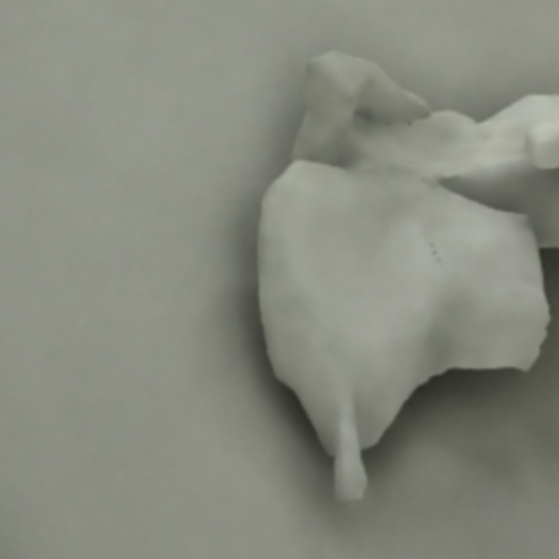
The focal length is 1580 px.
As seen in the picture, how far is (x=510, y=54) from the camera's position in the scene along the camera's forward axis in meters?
0.316

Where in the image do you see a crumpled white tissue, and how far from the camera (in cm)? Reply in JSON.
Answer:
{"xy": [387, 238], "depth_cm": 25.2}

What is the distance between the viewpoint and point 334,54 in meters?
0.269

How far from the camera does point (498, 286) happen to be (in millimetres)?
251

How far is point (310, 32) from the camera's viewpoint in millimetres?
296

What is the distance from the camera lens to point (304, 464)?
24.3cm

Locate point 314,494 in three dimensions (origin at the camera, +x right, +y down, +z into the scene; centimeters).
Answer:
(0.5, 3.2, 24.1)

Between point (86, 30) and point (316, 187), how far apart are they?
0.053 m

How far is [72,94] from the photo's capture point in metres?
0.265

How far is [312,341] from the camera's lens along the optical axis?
0.793ft

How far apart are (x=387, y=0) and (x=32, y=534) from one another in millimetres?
139

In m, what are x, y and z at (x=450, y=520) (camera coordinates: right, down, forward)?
(0.026, 0.037, 0.248)

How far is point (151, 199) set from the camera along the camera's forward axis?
259mm

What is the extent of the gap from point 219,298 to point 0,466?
48 millimetres
